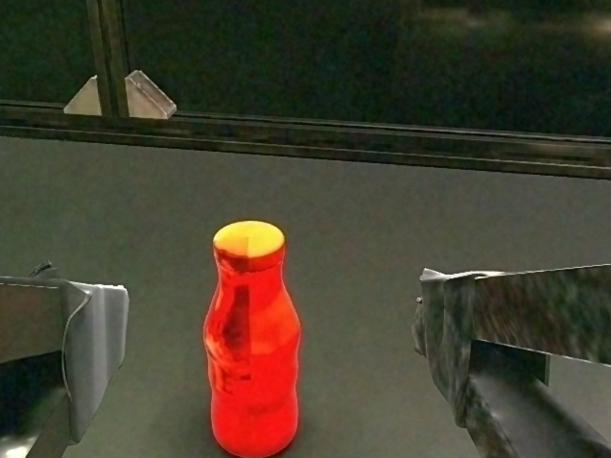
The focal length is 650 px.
The horizontal offset in the image from the tool tip to the red bottle at 247,416 is 0.9 centimeters left.
The left/right gap between the gripper fingers and pixel 220,253 measures 1.6 centimeters left.
To point right at the red bottle at 247,416, the image-frame shift for the gripper is down.
